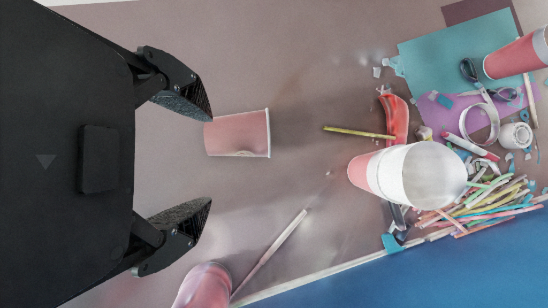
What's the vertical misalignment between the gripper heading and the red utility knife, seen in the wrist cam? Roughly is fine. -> 3 in up
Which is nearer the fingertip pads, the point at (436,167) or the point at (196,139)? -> the point at (196,139)
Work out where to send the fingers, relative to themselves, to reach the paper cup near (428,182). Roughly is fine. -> 10 in right, then 1 in down, then 3 in forward
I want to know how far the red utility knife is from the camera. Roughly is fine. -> 13 in
